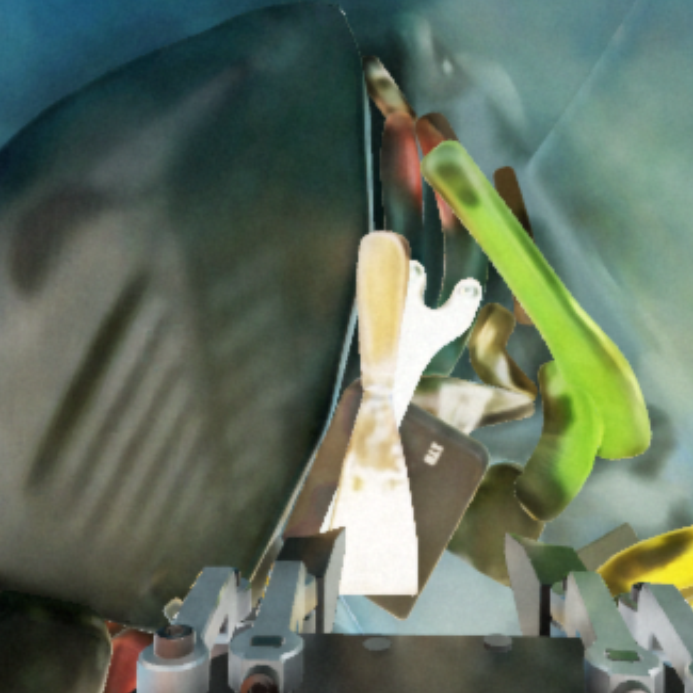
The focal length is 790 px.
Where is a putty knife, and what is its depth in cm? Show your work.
Pixel: (384, 284)
Endpoints: (364, 237), (374, 594)
Size in pixels = √((374 - 364)² + (594 - 237)²) = 357 px
Physical size ≈ 17.4 cm
Distance from the camera = focal length × physical size / size in pixels = 790 × 17.4 / 357 = 38.5 cm
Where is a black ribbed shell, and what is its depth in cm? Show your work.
Pixel: (180, 201)
Endpoints: (28, 592), (167, 44)
Size in pixels = √((167 - 28)² + (592 - 44)²) = 565 px
Physical size ≈ 22.5 cm
Distance from the camera = focal length × physical size / size in pixels = 790 × 22.5 / 565 = 31.5 cm
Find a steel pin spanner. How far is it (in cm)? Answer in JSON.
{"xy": [463, 303], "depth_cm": 40.9}
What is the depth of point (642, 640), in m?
0.14
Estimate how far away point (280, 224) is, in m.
0.34
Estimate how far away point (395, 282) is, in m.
0.40
